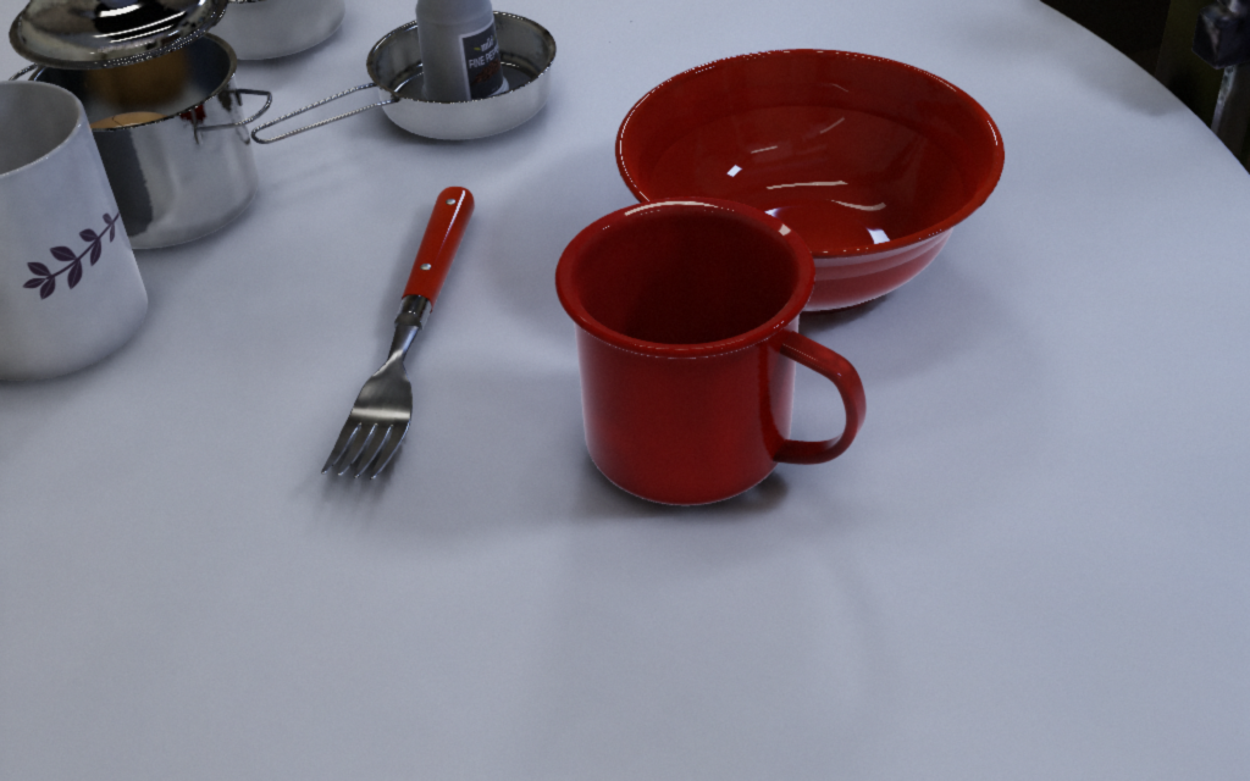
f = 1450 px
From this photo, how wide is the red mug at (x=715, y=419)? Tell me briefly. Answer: Maybe 3.5 inches.
